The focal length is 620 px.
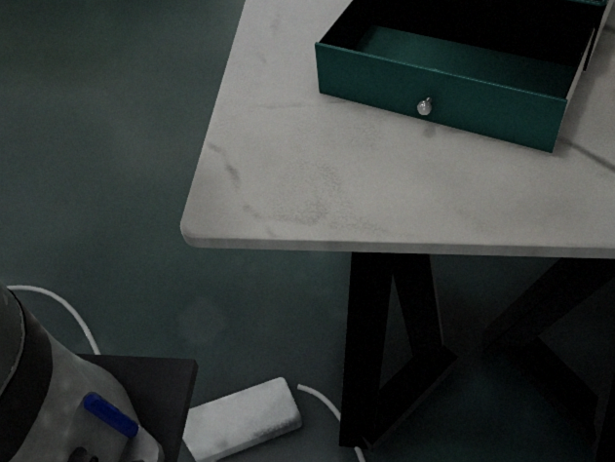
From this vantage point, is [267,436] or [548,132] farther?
[267,436]

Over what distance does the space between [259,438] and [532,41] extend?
0.826 m

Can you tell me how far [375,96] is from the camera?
24.50 inches

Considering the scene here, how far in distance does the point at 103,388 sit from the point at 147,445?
0.050 metres

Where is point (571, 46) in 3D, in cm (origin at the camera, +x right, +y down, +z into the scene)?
(26.4, -18.5, 62.3)

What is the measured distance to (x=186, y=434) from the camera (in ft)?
3.770

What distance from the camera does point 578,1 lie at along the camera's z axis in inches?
23.15

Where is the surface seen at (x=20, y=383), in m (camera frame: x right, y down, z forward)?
(-0.148, 0.079, 0.323)

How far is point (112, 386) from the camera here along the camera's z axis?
1.441 ft

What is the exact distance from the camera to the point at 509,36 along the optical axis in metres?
0.647

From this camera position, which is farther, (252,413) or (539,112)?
(252,413)

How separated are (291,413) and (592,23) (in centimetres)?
83.5

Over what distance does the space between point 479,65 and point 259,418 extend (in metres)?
0.774

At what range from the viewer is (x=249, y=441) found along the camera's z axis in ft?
3.726

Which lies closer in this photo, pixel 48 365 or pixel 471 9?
pixel 48 365

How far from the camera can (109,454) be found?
402mm

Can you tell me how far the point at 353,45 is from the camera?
0.688 m
